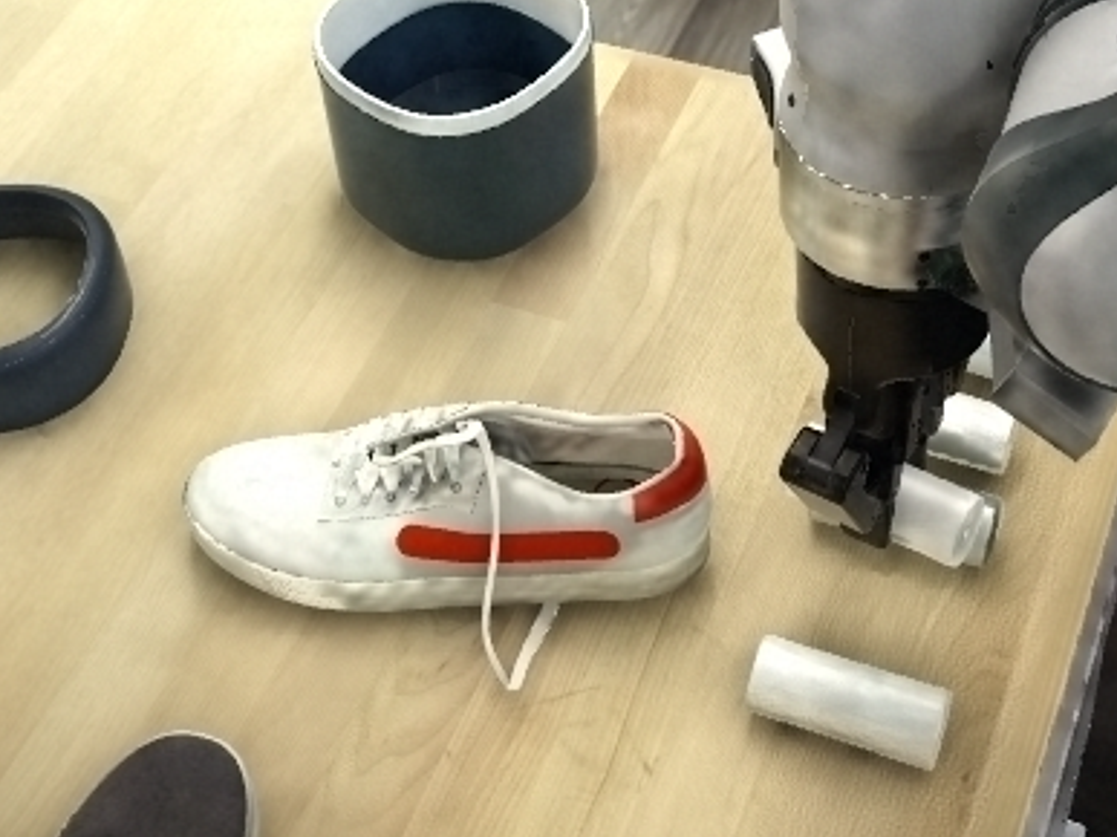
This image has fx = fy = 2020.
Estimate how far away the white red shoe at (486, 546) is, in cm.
90.4
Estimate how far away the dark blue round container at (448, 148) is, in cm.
103.6
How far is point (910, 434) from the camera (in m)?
0.781
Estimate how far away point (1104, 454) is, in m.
0.936
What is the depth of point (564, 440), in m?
0.922
